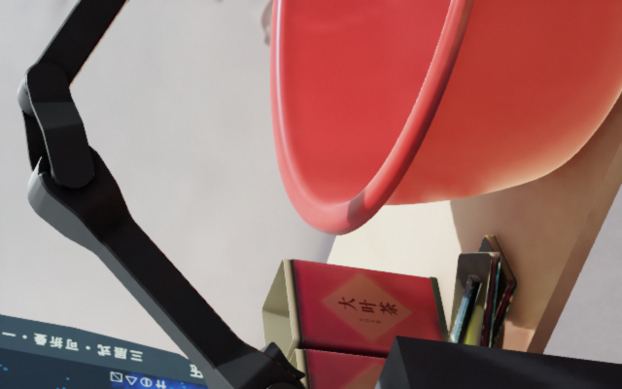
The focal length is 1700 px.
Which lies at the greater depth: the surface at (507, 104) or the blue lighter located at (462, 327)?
blue lighter located at (462, 327)

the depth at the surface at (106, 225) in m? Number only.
1.4

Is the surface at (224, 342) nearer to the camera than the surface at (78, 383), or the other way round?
surface at (224, 342)

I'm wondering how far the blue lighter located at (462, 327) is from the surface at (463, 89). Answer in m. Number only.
0.4

